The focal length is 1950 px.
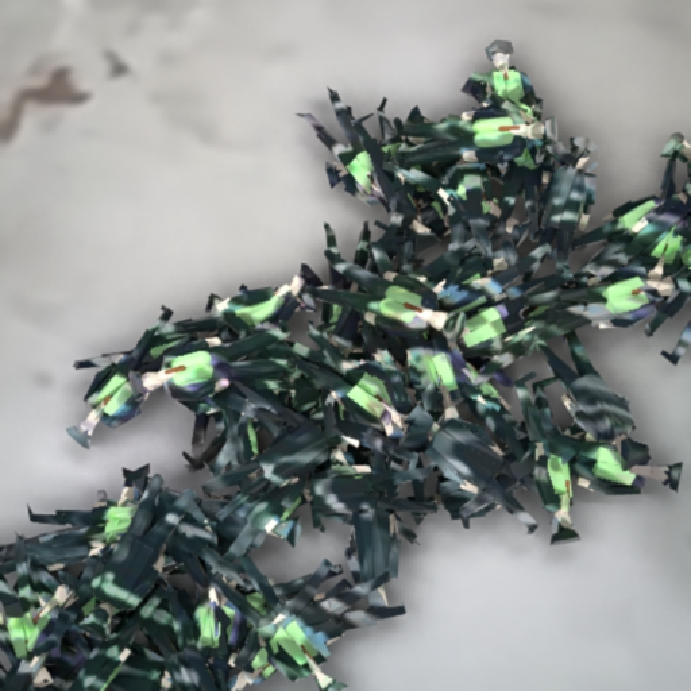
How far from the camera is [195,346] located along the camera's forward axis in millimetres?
416

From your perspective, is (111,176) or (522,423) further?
(111,176)

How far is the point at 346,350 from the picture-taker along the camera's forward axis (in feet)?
1.378

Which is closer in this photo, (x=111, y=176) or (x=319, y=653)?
(x=319, y=653)

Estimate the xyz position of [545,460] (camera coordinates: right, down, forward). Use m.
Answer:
(0.041, 0.024, 0.397)

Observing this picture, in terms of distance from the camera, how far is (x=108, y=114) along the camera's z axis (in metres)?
0.460

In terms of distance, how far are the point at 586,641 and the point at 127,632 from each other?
9.4 cm

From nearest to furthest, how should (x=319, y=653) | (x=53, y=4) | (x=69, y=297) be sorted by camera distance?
(x=319, y=653) → (x=69, y=297) → (x=53, y=4)

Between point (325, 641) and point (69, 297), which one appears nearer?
point (325, 641)

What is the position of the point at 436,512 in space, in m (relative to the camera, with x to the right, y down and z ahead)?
(0.019, 0.034, 0.396)

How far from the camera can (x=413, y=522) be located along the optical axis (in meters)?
0.410

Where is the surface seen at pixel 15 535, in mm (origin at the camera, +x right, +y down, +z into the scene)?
(-72, 41, 424)

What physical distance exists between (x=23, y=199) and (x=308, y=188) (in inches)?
2.67

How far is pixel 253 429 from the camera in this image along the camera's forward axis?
41.4cm

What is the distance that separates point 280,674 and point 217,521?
0.034m

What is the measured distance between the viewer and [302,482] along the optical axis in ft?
1.336

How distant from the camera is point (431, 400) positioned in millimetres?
403

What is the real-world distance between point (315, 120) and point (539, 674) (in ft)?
0.444

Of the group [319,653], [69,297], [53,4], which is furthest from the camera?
[53,4]

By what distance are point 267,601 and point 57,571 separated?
5.1cm

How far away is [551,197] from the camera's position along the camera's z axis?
42.3 centimetres

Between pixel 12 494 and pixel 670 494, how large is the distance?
5.61 inches

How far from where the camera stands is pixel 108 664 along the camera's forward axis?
0.394 metres
